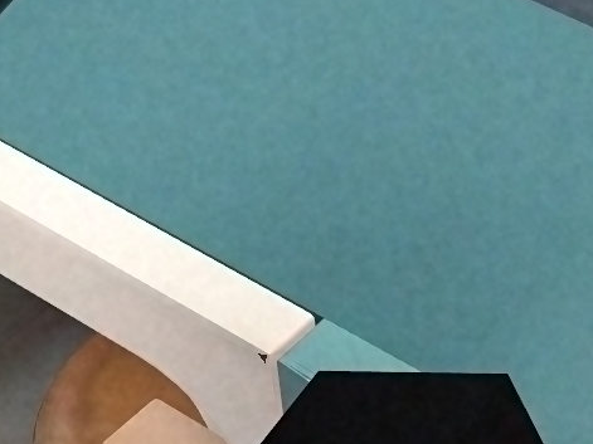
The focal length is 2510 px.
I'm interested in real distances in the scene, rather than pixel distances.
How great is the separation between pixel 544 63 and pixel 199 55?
5.9 centimetres

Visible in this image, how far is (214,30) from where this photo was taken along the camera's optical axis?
438 mm

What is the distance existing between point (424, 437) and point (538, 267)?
14.8 centimetres

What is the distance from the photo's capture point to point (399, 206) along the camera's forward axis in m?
0.402

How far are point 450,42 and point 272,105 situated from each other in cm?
3.3

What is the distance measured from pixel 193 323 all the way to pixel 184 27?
0.070m

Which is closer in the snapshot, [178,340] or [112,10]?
[178,340]

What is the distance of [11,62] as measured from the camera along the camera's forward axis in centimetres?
43.7

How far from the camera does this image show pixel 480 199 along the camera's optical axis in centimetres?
40.1

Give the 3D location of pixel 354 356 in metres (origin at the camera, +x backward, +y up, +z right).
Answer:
(-0.379, -0.020, 0.009)

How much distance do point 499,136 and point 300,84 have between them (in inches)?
1.44

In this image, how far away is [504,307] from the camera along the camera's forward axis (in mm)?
384

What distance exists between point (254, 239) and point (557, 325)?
0.051 m

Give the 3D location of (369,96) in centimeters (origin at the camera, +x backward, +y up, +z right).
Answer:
(-42.2, 2.1, 1.2)

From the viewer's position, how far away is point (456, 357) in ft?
1.237

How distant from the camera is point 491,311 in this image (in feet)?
1.258

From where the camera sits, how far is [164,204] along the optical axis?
407mm

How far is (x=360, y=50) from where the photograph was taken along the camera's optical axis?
431 millimetres

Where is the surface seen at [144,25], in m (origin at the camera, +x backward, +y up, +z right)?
(-0.441, 0.034, -0.027)
